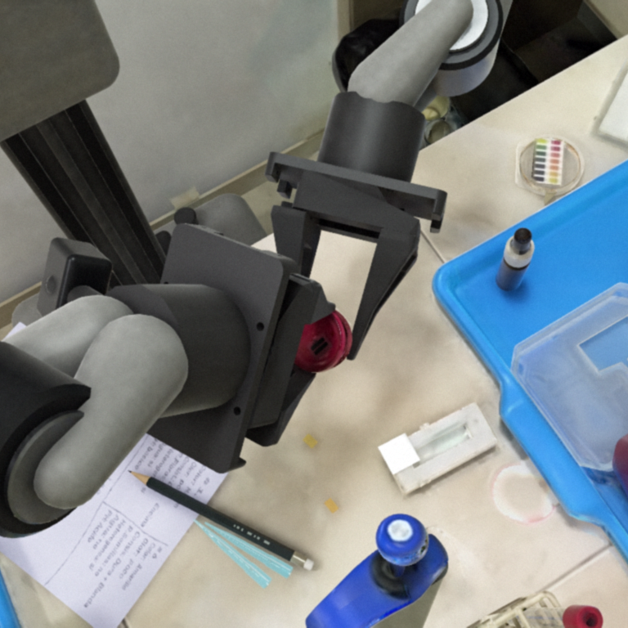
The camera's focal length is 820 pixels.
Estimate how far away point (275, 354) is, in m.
0.372
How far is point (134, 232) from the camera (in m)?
1.098
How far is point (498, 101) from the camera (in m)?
1.462
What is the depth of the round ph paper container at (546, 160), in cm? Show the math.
Physical size ≈ 5.7 cm
Edge pixels: (517, 146), (576, 184)
Size in pixels = √((576 - 517)² + (184 - 146)²) = 70 px
Distance = focal length · physical size / size in pixels = 820 · 5.7 / 70 = 66.8 cm
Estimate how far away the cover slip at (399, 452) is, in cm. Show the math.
Physical size ≈ 2.2 cm
Edge pixels: (385, 460), (412, 446)
Size in pixels = √((412 - 385)² + (460 - 446)²) = 30 px
Distance = focal length · physical size / size in pixels = 820 · 2.2 / 30 = 60.1 cm
